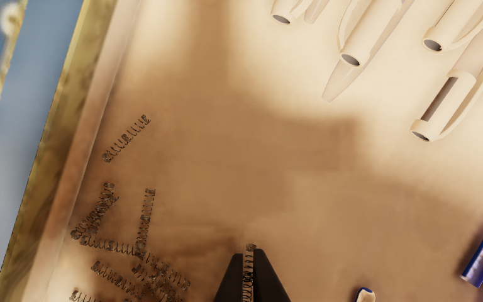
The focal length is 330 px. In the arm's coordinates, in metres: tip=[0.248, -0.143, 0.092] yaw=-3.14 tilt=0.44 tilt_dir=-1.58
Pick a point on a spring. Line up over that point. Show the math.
Spring: at (111, 186)
Spot straight below the gripper: (246, 247)
Error right in the picture ≈ -0.052 m
Error up in the picture ≈ 0.026 m
Picture right, in the arm's axes = (cos(yaw), sin(yaw)) = (cos(-3.14), sin(-3.14)) = (-1.000, -0.002)
Picture up, in the arm's axes = (-sin(yaw), cos(yaw)) = (0.002, -1.000)
Move = error right × picture right + error up × picture up = -0.052 × (-1.000, -0.002) + 0.026 × (0.002, -1.000) = (0.052, -0.026) m
Goal = tip + move = (0.248, -0.143) + (0.052, -0.026) = (0.300, -0.169) m
Length of the move = √(0.052² + (-0.026)²) = 0.058 m
Lined up already (within 0.02 m)? 0.058 ≥ 0.02, so no
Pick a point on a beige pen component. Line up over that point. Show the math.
Beige pen component: at (371, 29)
Spot straight below the gripper: (246, 247)
Error right in the picture ≈ 0.042 m
Error up in the picture ≈ 0.082 m
Picture right, in the arm's axes = (cos(yaw), sin(yaw)) = (cos(-3.14), sin(-3.14)) = (-1.000, -0.002)
Picture up, in the arm's axes = (-sin(yaw), cos(yaw)) = (0.002, -1.000)
Move = error right × picture right + error up × picture up = 0.042 × (-1.000, -0.002) + 0.082 × (0.002, -1.000) = (-0.042, -0.082) m
Goal = tip + move = (0.248, -0.143) + (-0.042, -0.082) = (0.206, -0.225) m
Length of the move = √((-0.042)² + (-0.082)²) = 0.092 m
Lined up already (within 0.02 m)? 0.092 ≥ 0.02, so no
